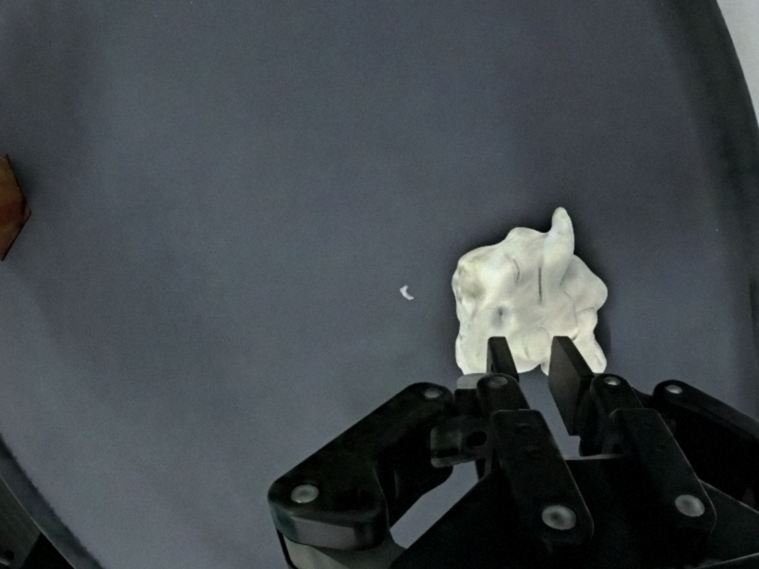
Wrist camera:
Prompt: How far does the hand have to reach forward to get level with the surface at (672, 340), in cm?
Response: Around 5.0 centimetres forward.

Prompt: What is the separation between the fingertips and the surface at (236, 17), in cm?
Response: I estimate 20.8 centimetres.

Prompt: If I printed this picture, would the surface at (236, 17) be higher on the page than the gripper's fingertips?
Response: Yes.

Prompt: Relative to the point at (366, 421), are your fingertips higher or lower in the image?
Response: In the image, the fingertips appear higher than the point at (366, 421).

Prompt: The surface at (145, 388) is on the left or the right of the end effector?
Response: Left, judging by the image.

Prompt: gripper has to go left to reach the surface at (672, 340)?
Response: no

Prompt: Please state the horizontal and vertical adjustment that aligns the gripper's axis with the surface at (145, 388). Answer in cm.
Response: It's 21.7 centimetres left and 4.6 centimetres down.

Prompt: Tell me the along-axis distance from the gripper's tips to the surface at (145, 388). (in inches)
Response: The surface at (145, 388) is 2.0 inches ahead.

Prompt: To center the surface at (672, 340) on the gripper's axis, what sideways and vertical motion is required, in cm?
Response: Move the gripper 9.3 centimetres right and 1.1 centimetres down.

